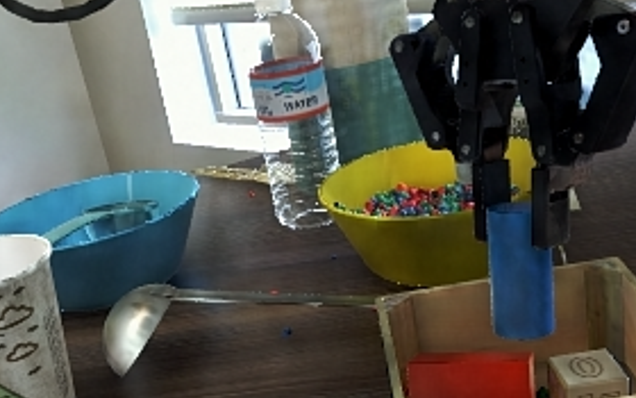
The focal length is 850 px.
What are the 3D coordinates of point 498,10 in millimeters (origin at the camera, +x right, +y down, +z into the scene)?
(79, -82, 373)

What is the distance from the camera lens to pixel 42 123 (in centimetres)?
215.3

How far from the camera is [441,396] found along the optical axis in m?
0.41

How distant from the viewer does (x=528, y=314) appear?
1.258ft

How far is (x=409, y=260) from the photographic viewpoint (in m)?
0.57

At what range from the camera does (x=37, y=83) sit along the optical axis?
213.5cm

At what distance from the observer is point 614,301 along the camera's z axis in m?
0.44

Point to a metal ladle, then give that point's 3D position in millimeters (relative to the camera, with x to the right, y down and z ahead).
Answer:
(116,346), at (-123, 91, 525)

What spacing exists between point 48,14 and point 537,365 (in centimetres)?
30.5

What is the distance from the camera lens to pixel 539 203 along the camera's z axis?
372 mm

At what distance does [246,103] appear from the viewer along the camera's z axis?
215.4 cm

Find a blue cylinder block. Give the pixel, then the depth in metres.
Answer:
[509, 301], 0.385 metres

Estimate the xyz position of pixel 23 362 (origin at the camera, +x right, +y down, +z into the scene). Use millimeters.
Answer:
(-152, 85, 443)
